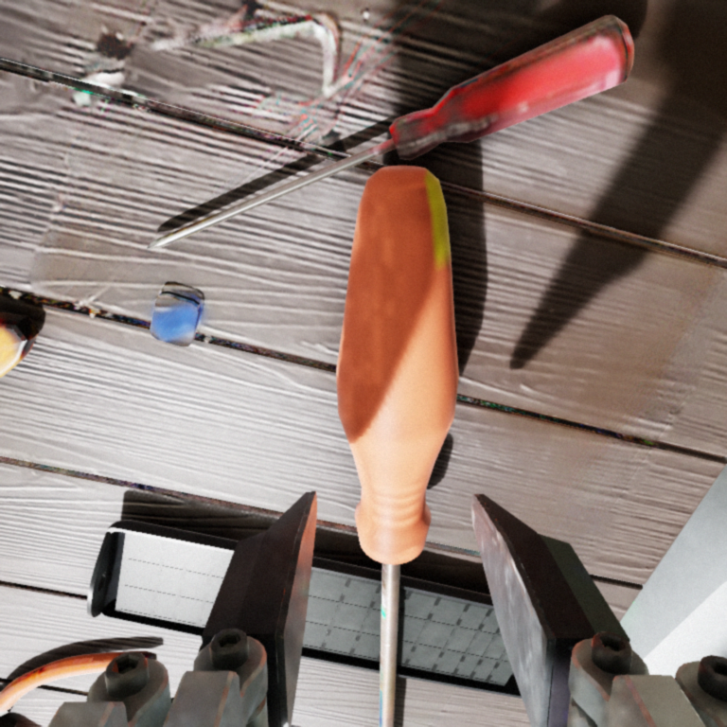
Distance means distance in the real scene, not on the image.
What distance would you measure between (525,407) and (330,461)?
61 mm

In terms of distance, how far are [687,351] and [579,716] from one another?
4.52 inches

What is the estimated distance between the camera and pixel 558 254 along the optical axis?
0.147m

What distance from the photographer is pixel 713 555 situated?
0.331m

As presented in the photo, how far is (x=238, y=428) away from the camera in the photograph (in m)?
0.171

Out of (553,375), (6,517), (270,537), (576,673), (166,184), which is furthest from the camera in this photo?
(6,517)

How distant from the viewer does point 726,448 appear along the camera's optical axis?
175mm

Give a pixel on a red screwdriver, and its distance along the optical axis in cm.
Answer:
(499, 95), 11.8 cm

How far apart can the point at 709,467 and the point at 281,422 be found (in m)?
0.134

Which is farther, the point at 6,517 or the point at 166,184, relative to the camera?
the point at 6,517

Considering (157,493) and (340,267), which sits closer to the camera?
(340,267)

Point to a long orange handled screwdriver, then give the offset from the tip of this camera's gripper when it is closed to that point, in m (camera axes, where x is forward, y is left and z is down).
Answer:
[399,249], offset (-0.028, 0.000, -0.059)

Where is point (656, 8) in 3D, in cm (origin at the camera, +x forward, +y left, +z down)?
(12.3, -6.3, -7.7)

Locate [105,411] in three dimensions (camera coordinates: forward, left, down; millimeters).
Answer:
(168, 76, 14)

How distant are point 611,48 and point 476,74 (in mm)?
28

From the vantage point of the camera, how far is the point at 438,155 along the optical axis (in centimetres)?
13.6

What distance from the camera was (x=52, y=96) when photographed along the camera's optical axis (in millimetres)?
129

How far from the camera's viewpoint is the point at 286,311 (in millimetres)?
154

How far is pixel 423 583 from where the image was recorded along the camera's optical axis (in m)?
0.191
